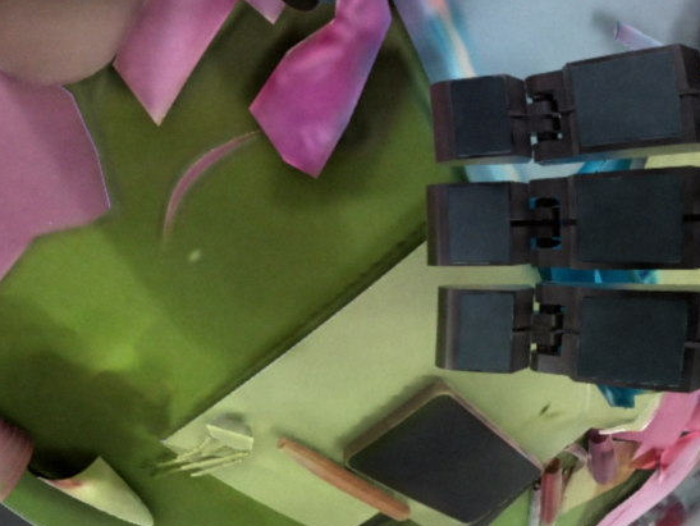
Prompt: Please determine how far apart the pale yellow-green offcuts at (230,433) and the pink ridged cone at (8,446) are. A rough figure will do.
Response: I'd say 13 cm.

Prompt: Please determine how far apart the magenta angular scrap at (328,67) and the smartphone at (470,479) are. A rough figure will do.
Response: I'd say 26 cm.

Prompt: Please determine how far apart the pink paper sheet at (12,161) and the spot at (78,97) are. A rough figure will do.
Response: I'd say 4 cm.

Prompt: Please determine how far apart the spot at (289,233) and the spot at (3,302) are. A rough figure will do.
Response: I'd say 15 cm.

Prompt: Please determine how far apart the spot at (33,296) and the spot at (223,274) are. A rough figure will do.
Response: I'd say 9 cm.

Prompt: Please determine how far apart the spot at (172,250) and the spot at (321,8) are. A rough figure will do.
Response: I'd say 12 cm.

